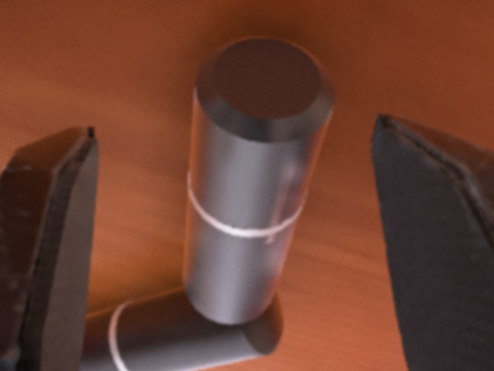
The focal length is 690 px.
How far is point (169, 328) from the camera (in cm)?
17.1
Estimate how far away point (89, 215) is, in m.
0.093
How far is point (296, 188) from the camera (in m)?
0.110
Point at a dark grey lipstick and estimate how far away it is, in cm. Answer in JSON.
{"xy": [246, 152], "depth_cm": 9.9}
